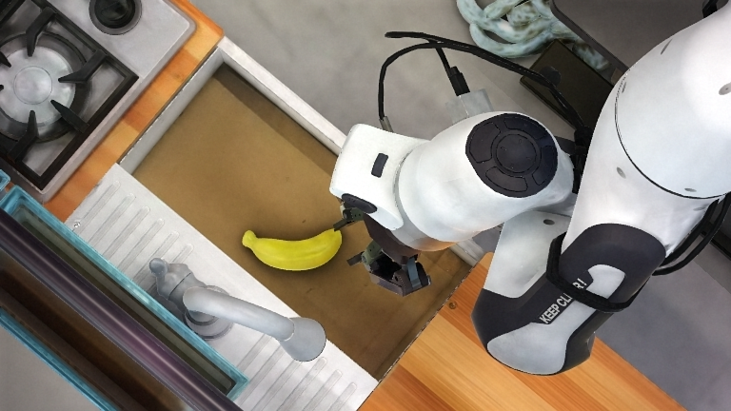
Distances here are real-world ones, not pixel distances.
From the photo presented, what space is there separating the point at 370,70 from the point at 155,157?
1.822ft

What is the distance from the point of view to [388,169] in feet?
4.94

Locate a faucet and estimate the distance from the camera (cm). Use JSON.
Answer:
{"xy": [201, 305], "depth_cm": 148.2}

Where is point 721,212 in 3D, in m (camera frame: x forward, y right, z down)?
(1.245, 0.245, 0.005)

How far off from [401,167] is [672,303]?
85.6cm

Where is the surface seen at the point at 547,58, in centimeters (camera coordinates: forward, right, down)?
(226.6, 22.8, -18.4)

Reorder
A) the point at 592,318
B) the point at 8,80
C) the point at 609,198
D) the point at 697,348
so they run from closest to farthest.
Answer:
the point at 609,198 < the point at 592,318 < the point at 8,80 < the point at 697,348

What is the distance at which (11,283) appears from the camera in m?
1.59

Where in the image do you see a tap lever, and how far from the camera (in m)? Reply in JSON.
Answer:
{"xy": [167, 270], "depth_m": 1.631}

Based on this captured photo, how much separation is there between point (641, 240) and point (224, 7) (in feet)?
3.75

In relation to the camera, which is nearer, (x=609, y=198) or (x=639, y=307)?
(x=609, y=198)

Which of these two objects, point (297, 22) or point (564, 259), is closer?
point (564, 259)

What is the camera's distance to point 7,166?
169.0 centimetres

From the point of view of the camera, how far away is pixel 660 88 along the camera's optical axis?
1.17m

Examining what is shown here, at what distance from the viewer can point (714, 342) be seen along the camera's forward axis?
7.406 feet

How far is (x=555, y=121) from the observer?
228.9cm

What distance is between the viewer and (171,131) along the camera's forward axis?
1.80 metres

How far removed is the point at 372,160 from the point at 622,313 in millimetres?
837

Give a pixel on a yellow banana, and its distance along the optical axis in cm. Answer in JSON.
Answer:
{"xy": [280, 257], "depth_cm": 176.0}

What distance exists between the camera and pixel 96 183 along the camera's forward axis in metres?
1.70
